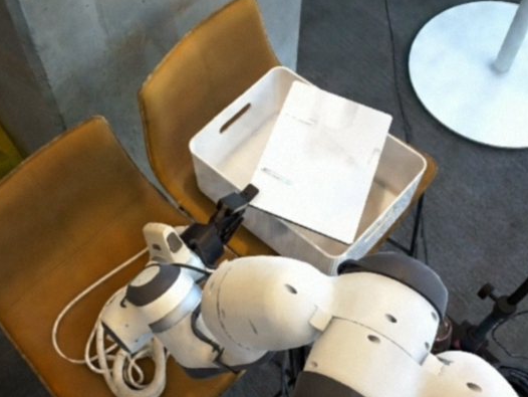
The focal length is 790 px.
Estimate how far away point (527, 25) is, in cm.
243.4
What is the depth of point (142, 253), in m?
1.648
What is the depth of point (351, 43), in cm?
277.2
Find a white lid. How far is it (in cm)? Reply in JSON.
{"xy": [327, 196], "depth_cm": 138.5}
